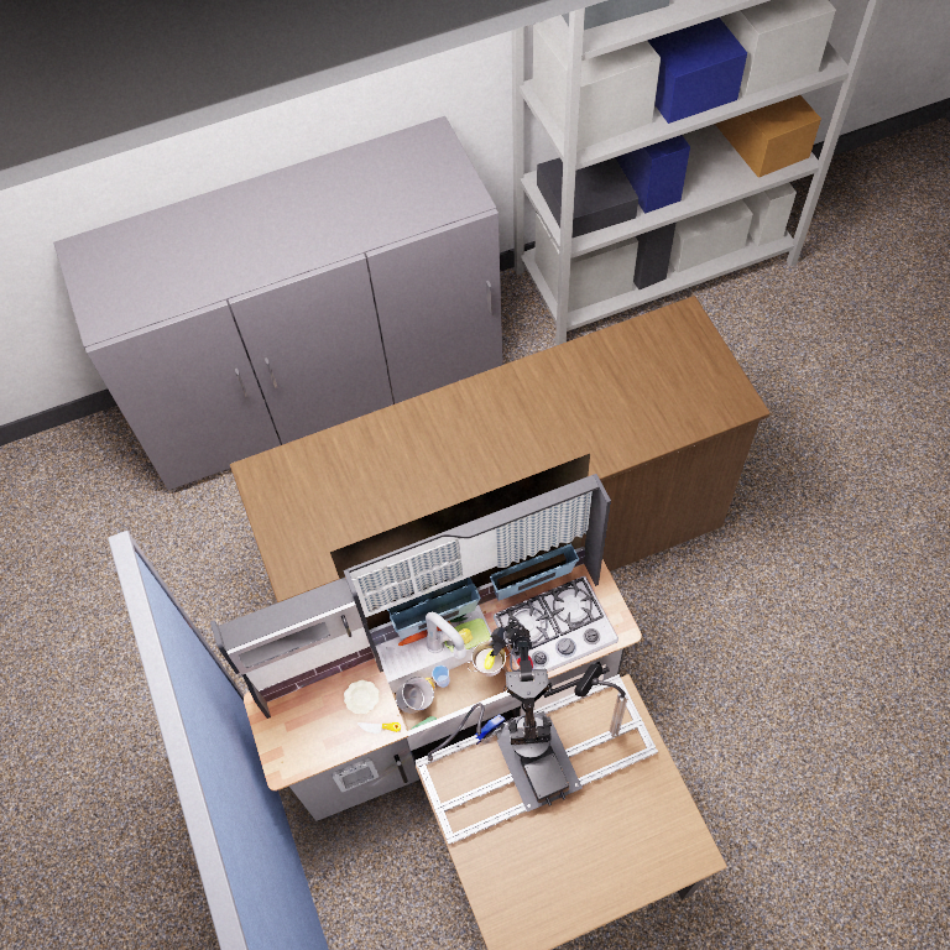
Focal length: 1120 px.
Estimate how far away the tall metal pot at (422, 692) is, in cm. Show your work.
Real size ≈ 10.6 cm
Edges: (397, 704), (431, 686)
Size in the image = √((431 - 397)² + (704 - 686)²) = 38 px
Depth = focal length × real size / size in the image = 1120 × 10.6 / 38 = 312.4 cm
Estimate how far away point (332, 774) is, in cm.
305.6
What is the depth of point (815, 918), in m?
3.258
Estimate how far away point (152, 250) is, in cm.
340.6
